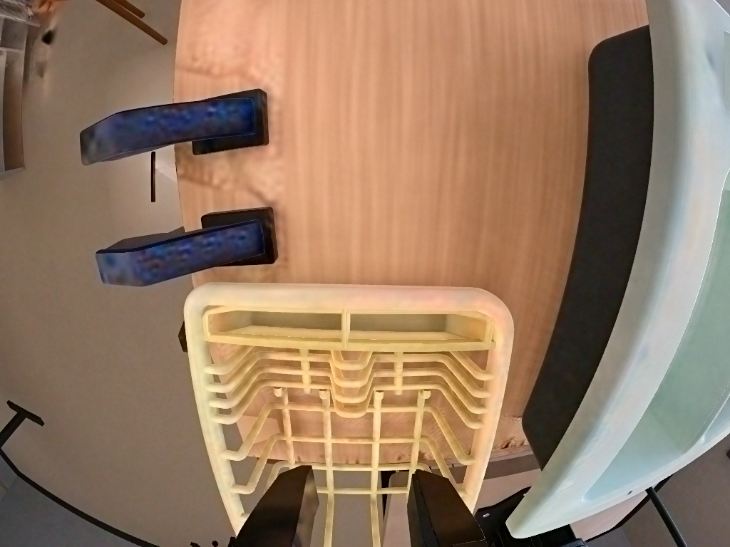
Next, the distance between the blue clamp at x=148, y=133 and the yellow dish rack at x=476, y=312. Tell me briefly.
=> 137 millimeters
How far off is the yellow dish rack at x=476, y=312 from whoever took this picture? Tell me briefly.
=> About 112 millimeters from the camera.
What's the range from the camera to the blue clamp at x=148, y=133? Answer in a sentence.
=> It's roughly 87 millimeters from the lens.
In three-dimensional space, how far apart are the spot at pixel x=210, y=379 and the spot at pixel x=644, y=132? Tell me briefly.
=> Around 198 millimeters.
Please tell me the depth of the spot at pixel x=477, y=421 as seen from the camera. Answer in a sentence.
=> That's 120 millimeters.
